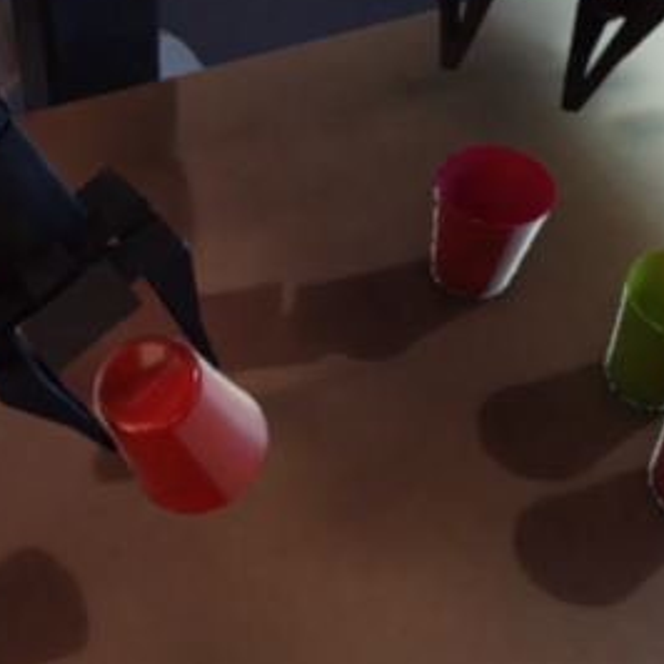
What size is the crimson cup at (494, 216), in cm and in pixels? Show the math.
True size ~ 9.8 cm
Opposite edges: (489, 294), (499, 147)
Apparent size = sqrt((499 - 489)**2 + (294 - 147)**2) = 147 px
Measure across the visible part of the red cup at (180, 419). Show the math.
True size ~ 6.5 cm
Opposite edges: (131, 469), (223, 377)
Apparent size = sqrt((223 - 131)**2 + (469 - 377)**2) = 130 px
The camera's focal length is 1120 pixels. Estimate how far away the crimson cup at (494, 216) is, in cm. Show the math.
Depth = focal length * true size / apparent size = 1120 * 9.8 / 147 = 74.7 cm
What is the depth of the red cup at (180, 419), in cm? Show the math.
Depth = focal length * true size / apparent size = 1120 * 6.5 / 130 = 56.0 cm
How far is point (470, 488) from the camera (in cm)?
68.7
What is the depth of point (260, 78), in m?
0.924
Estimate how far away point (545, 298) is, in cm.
77.8
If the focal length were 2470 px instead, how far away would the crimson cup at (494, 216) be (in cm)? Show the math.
Depth = focal length * true size / apparent size = 2470 * 9.8 / 147 = 164.7 cm
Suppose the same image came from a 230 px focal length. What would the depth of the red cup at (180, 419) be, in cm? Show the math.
Depth = focal length * true size / apparent size = 230 * 6.5 / 130 = 11.5 cm
